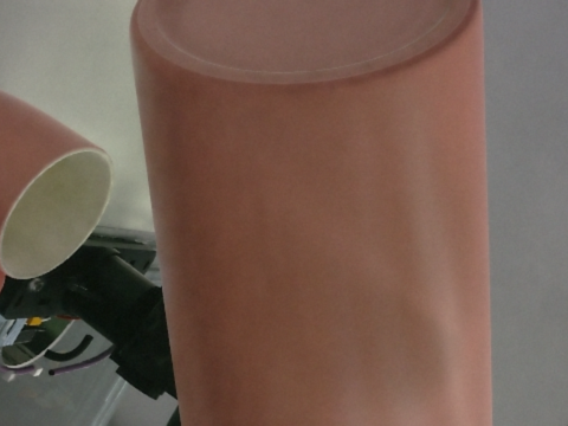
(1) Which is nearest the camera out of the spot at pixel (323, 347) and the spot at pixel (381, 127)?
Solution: spot at pixel (381, 127)
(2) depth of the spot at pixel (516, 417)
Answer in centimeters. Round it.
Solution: 86
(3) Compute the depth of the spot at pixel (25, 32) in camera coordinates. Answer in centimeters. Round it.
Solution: 46
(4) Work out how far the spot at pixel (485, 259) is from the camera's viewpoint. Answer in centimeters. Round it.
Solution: 15
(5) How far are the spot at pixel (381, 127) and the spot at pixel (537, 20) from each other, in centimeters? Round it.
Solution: 86
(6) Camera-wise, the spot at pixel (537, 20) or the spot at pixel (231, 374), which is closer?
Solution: spot at pixel (231, 374)
